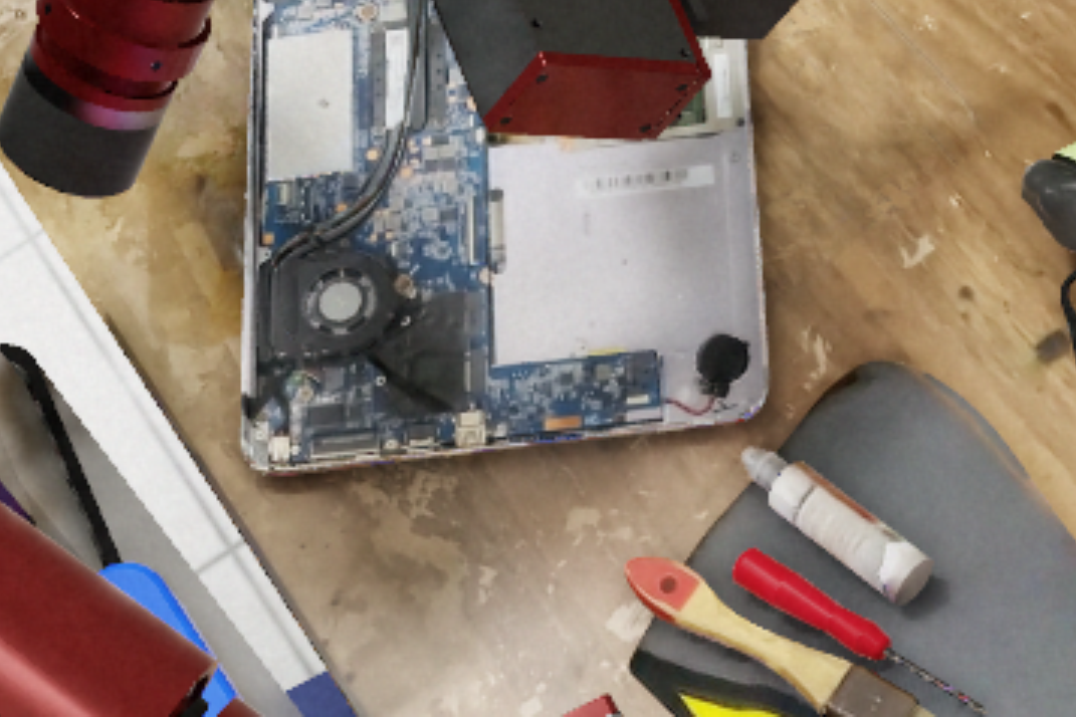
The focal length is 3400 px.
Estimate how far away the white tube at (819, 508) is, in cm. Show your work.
Real size: about 9.4 cm
Edge pixels: (744, 450), (922, 588)
Apparent size = sqrt((922 - 744)^2 + (588 - 450)^2) = 225 px
Depth = focal length * real size / apparent size = 3400 * 9.4 / 225 = 142.0 cm
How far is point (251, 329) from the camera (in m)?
1.515
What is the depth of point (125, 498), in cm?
160.1
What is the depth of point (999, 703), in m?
1.349
